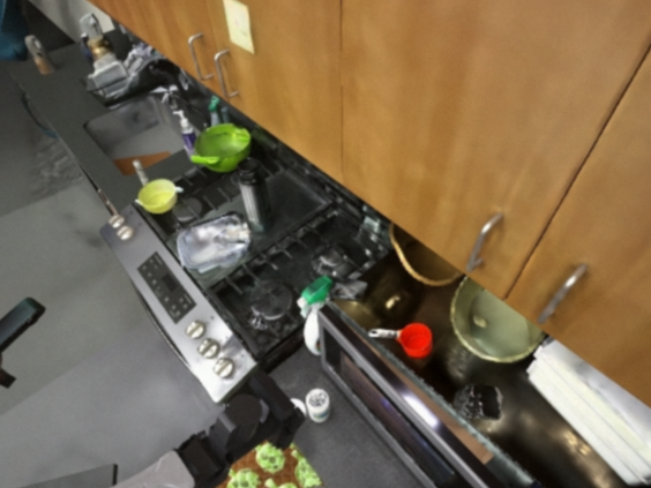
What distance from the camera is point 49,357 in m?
2.035

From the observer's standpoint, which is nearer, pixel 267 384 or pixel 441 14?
pixel 441 14

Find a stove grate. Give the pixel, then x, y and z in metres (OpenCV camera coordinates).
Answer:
(232, 320), at (-0.242, 0.197, 1.063)

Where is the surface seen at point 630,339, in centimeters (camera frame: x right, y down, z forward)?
(34.9, 10.9, 48.6)

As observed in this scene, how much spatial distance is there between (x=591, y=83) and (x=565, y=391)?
0.482m

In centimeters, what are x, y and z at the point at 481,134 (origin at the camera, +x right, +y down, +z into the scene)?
(18.1, -12.7, 47.8)

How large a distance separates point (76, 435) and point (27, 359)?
1.742 feet

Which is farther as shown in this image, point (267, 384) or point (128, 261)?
point (128, 261)

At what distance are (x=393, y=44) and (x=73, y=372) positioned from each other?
7.094ft

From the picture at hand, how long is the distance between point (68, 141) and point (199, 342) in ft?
4.090

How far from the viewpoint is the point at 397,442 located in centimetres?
88.6

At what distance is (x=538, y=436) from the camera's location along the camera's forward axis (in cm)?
68.4

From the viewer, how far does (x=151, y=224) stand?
128.4 cm

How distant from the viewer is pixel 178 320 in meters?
1.120

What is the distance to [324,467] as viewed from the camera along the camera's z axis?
93.9 centimetres

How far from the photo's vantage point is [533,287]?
55.5cm

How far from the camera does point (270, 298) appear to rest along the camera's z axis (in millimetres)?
1147

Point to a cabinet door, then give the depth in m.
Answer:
(292, 29), 0.631 m

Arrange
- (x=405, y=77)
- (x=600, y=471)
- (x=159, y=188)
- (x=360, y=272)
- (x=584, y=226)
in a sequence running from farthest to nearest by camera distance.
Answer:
(x=159, y=188) → (x=360, y=272) → (x=600, y=471) → (x=405, y=77) → (x=584, y=226)
